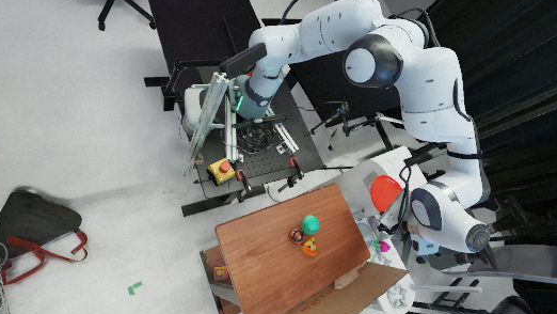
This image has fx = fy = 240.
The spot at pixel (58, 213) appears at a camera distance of 1.109 m.
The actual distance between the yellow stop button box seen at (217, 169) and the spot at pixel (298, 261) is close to 0.454 m.
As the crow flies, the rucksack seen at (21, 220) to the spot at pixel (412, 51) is 1.694 m.
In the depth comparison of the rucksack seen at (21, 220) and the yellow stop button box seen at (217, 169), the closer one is the yellow stop button box.
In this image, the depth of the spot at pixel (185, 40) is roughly 1.124 m.
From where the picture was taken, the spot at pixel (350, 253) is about 0.981 m away.
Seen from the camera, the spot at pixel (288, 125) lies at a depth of 1.185 m.
